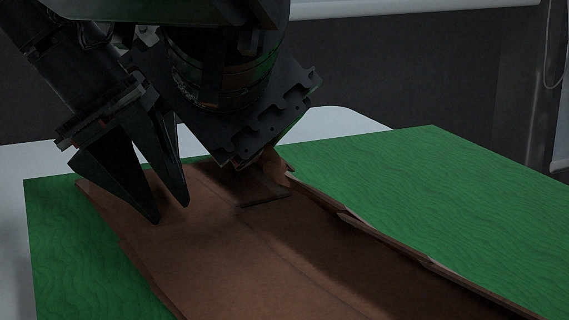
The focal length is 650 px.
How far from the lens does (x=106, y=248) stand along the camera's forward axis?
1.565ft

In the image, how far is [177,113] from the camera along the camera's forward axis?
37.4cm

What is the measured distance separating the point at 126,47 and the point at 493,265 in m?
0.30

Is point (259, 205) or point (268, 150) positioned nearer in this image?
point (268, 150)

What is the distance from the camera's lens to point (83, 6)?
0.735 feet

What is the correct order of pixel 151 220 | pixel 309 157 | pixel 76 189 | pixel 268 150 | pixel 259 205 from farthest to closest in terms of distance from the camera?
1. pixel 309 157
2. pixel 76 189
3. pixel 259 205
4. pixel 151 220
5. pixel 268 150

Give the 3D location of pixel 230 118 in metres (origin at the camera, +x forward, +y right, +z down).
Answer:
(0.377, -0.031, -0.024)

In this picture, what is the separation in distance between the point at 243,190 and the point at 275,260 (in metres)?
0.13

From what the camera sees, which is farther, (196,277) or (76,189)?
(76,189)

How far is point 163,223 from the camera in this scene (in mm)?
502

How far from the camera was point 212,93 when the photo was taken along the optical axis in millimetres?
261

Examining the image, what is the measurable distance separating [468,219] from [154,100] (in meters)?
0.26

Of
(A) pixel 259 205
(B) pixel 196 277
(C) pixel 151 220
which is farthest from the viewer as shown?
(A) pixel 259 205

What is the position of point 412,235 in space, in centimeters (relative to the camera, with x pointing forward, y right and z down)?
(49.5, 9.8, 5.8)

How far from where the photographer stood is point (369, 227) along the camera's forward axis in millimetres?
387

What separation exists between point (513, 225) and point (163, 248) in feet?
0.89

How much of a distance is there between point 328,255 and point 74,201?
0.24 meters

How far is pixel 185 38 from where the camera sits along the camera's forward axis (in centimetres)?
27.4

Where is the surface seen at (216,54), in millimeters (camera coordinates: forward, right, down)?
(264, -27, -43)

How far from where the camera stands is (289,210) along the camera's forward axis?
529mm

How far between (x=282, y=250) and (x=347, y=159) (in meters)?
0.21

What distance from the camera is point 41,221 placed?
0.52 meters
